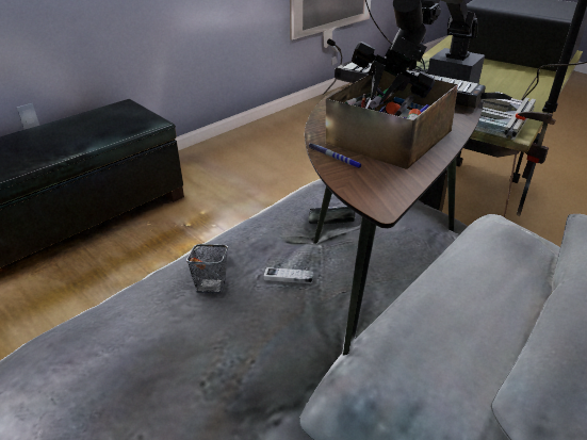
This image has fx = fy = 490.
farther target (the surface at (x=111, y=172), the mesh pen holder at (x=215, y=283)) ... surface at (x=111, y=172)
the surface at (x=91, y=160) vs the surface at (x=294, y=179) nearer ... surface at (x=91, y=160)
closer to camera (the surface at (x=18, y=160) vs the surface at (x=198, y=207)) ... surface at (x=18, y=160)
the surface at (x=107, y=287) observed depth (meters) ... 2.09
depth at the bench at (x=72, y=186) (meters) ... 2.14
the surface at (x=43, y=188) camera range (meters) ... 2.05
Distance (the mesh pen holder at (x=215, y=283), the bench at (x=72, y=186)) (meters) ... 1.10
